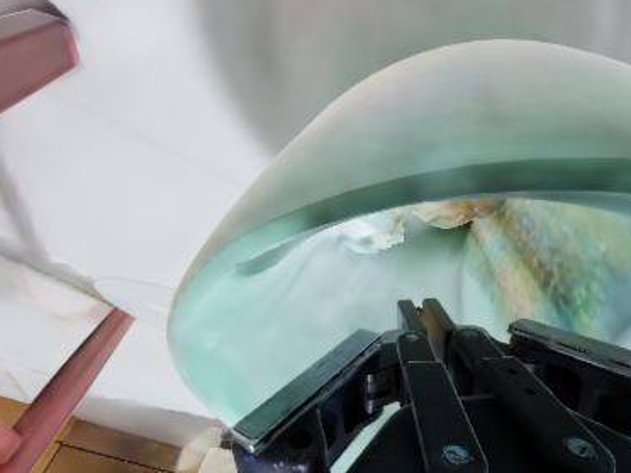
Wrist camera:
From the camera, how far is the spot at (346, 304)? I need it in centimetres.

I'd estimate 26.8 cm.

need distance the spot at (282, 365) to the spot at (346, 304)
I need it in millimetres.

They're about 88 mm apart.

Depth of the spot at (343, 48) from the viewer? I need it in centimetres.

27.2 cm.

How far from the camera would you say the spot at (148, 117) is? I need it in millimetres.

Its depth is about 345 mm.

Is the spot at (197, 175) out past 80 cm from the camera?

no

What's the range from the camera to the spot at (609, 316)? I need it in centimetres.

The spot at (609, 316) sits about 11.8 cm away.

